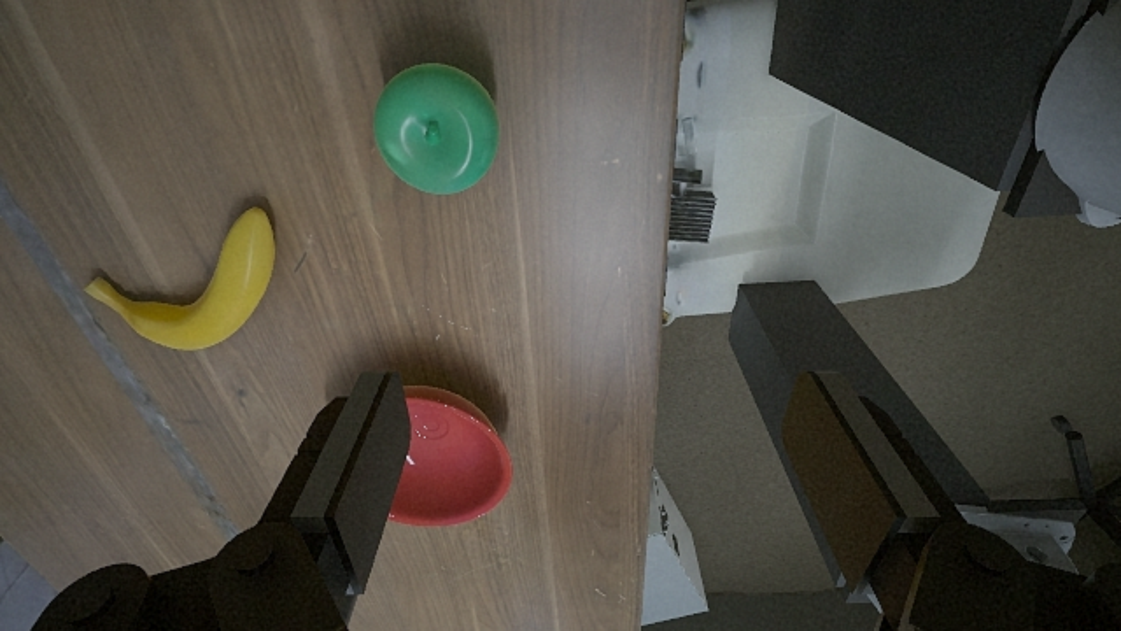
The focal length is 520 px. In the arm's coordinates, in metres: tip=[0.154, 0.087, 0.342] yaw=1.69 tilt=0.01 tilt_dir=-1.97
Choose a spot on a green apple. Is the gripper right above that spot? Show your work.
Green apple: pixel (456, 137)
Where the gripper would land: (577, 118)
Gap right in the image ≈ -0.067 m
Gap up in the image ≈ 0.005 m, ignoring height (the point only appears below the landing spot because of the viewpoint)
Image right, in the arm's axes = (cos(yaw), sin(yaw)) = (cos(1.69), sin(1.69)) = (-0.119, 0.993)
Image up, in the arm's axes = (-sin(yaw), cos(yaw)) = (-0.993, -0.119)
Move = gap right × image right + gap up × image up = -0.067 × (-0.119, 0.993) + 0.005 × (-0.993, -0.119) = (0.003, -0.067) m
Target = tip + move = (0.154, 0.087) + (0.003, -0.067) = (0.157, 0.020) m
Length of the move = √(0.003² + (-0.067)²) = 0.067 m
Lined up (within 0.02 m)? 0.067 ≥ 0.02, so no
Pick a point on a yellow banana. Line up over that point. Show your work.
Yellow banana: pixel (174, 330)
Where the gripper would land: (577, 118)
Gap right in the image ≈ -0.302 m
Gap up in the image ≈ -0.149 m
Image right, in the arm's axes = (cos(yaw), sin(yaw)) = (cos(1.69), sin(1.69)) = (-0.119, 0.993)
Image up, in the arm's axes = (-sin(yaw), cos(yaw)) = (-0.993, -0.119)
Move = gap right × image right + gap up × image up = -0.302 × (-0.119, 0.993) + (-0.149) × (-0.993, -0.119) = (0.184, -0.282) m
Target = tip + move = (0.154, 0.087) + (0.184, -0.282) = (0.338, -0.195) m
Length of the move = √(0.184² + (-0.282)²) = 0.337 m
Lined up already (within 0.02 m)? 0.337 ≥ 0.02, so no
